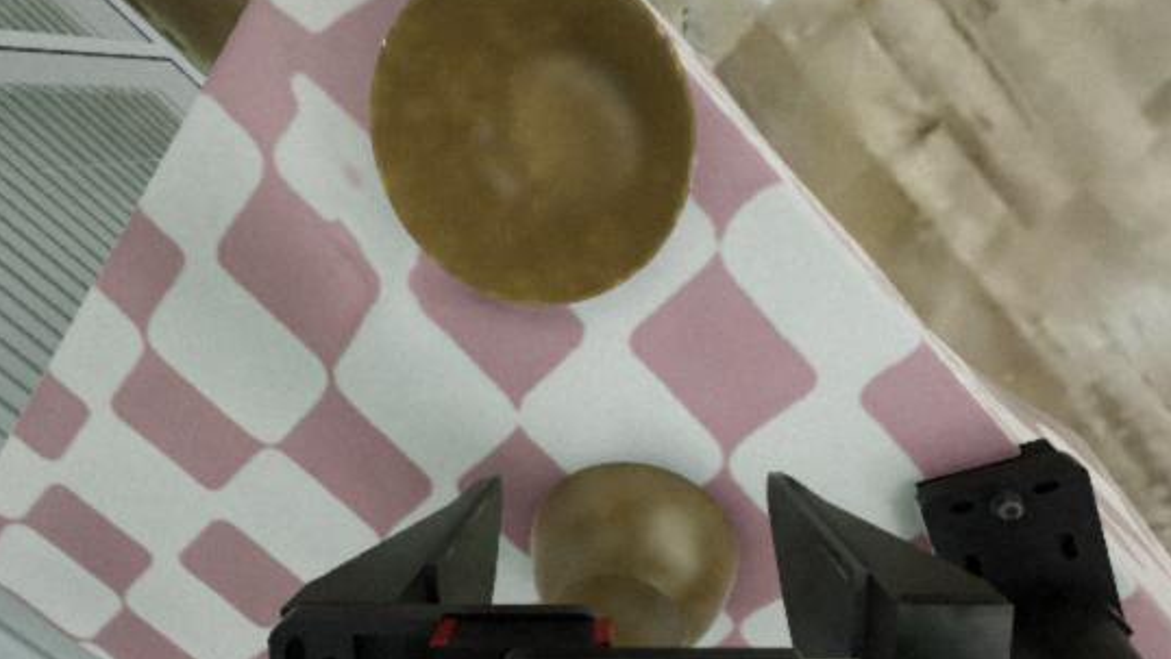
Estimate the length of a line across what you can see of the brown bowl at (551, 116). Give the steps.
Actual size ≈ 11.9 cm
Edge pixels: (370, 127), (695, 127)
Apparent size = 695 - 370 = 325 px
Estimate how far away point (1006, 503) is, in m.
0.258
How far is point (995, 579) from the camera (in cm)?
28.2
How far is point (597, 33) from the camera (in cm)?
22.6
